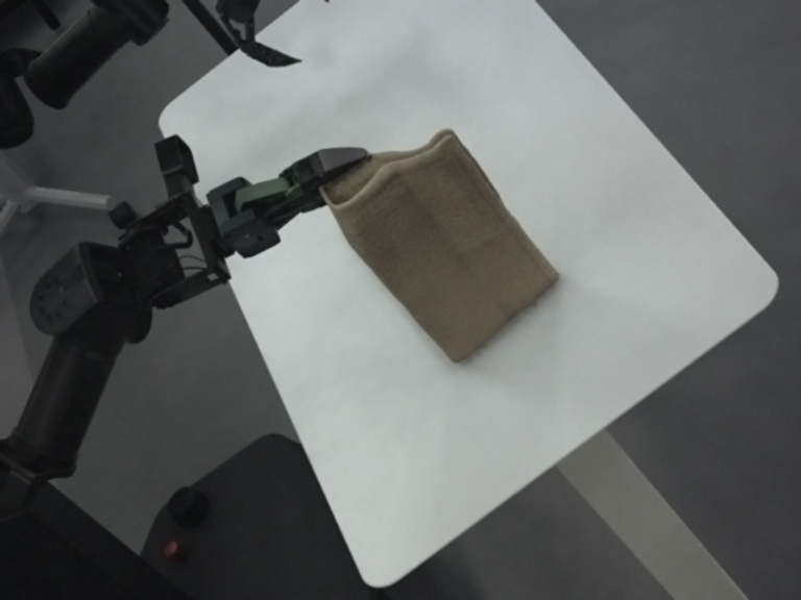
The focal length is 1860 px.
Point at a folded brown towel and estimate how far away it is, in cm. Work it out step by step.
Pixel: (443, 280)
Opposite edges: (381, 282), (498, 193)
Size in pixels = √((498 − 381)² + (282 − 193)²) = 147 px
Physical size ≈ 16.4 cm
Depth = focal length × physical size / size in pixels = 1860 × 16.4 / 147 = 207.5 cm
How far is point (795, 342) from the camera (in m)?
3.088
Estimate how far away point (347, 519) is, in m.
2.237
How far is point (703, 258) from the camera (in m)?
2.178
